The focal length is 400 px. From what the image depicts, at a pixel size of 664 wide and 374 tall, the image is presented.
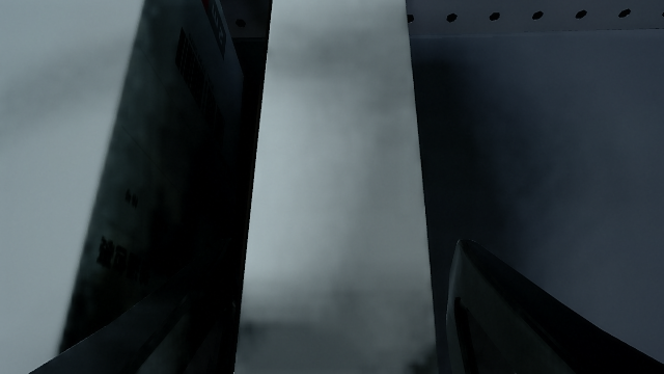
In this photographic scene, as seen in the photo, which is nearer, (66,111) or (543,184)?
(66,111)

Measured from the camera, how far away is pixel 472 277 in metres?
0.074

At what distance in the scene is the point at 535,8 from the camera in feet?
0.754

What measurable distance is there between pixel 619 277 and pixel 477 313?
129 millimetres

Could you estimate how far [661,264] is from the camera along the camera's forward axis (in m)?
0.162

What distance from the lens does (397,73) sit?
0.083 meters

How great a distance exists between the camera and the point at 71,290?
0.220 feet

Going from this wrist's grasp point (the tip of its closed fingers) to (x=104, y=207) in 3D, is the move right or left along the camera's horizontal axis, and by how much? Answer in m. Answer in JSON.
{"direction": "left", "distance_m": 0.047}

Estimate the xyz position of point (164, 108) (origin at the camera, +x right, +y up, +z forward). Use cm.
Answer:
(-4.6, 2.1, 10.8)

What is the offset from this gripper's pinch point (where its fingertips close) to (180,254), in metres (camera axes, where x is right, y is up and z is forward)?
(-0.046, -0.002, 0.025)

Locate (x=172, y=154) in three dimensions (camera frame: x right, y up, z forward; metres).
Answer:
(-0.045, 0.009, 0.112)

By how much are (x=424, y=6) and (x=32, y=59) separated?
0.653ft

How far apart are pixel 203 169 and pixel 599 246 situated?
16.2 centimetres

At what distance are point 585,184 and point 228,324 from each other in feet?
0.553

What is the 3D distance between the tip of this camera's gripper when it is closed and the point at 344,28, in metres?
0.053

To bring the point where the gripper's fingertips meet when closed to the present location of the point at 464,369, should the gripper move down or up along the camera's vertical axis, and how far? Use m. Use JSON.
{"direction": "down", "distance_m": 0.017}

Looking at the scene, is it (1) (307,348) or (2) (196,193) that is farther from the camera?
(2) (196,193)

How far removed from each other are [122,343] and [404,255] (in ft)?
0.140

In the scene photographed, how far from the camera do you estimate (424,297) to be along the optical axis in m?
0.064

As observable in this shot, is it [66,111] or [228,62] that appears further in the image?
[228,62]

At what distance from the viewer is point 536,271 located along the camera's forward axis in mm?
162

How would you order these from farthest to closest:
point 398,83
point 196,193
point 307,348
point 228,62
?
point 228,62 > point 196,193 > point 398,83 > point 307,348

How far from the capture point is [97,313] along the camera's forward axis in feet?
0.241

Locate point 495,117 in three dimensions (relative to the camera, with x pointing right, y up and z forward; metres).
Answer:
(0.081, 0.034, 0.196)

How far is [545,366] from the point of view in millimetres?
50

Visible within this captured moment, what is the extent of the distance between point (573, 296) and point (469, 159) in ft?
0.231

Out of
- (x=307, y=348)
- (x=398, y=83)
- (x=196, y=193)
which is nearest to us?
(x=307, y=348)
